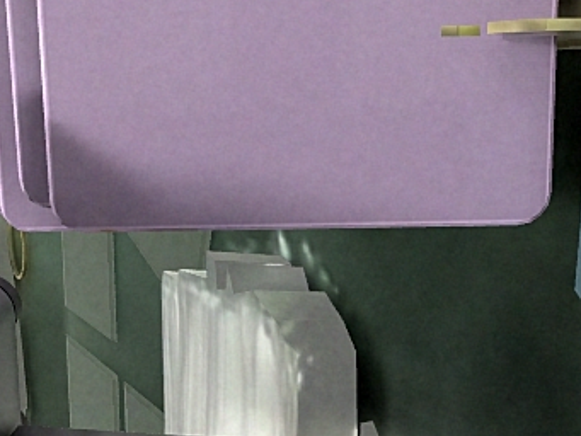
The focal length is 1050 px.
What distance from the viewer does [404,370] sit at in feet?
0.673

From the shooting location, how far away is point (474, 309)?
0.184 metres

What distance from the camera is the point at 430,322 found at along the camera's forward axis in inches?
7.73

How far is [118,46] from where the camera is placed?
11.0 cm

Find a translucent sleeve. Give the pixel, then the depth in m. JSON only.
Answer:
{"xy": [86, 384], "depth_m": 0.398}

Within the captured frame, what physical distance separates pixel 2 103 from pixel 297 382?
98 millimetres

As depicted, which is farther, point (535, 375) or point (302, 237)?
point (302, 237)

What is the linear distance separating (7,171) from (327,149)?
0.156 feet

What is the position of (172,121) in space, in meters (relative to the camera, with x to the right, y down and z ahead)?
(-0.012, -0.010, 0.112)

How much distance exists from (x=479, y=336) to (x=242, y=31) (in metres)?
0.092

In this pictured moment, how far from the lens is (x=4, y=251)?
19.49 inches

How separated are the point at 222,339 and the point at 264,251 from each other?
32 mm

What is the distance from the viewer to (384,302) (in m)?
0.210

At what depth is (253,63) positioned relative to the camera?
0.111m

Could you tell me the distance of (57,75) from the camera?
0.363 ft

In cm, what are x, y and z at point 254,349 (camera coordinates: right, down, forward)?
(-0.8, 2.8, 22.2)
